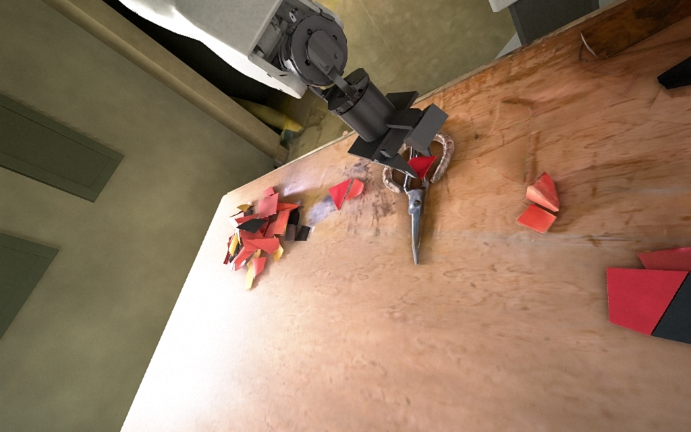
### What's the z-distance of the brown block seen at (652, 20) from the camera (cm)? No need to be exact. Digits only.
33

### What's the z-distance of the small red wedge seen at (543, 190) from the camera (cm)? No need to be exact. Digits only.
32

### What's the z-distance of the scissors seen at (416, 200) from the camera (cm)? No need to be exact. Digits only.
44

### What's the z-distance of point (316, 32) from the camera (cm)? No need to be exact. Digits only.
28

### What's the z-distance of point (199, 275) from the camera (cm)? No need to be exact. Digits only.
94

